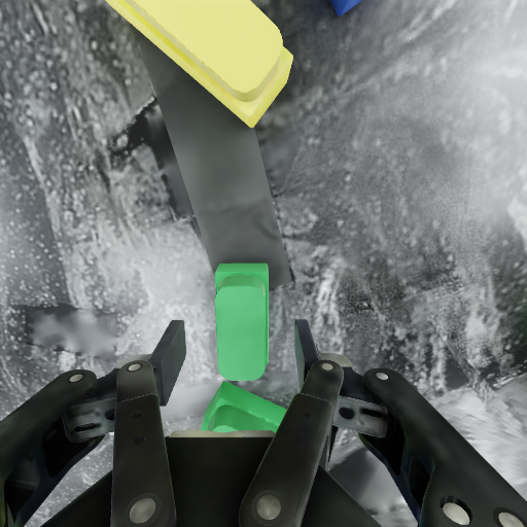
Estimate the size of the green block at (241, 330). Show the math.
Real size ~ 6.8 cm
Edges: (241, 263), (241, 380)
Size in pixels = 380 - 263 = 117 px
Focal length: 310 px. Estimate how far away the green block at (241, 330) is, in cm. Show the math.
Depth = focal length * real size / size in pixels = 310 * 6.8 / 117 = 18.0 cm
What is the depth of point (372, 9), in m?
0.162
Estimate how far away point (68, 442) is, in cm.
11.0
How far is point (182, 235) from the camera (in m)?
0.195
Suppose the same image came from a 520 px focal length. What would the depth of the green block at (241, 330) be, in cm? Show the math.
Depth = focal length * real size / size in pixels = 520 * 6.8 / 117 = 30.2 cm
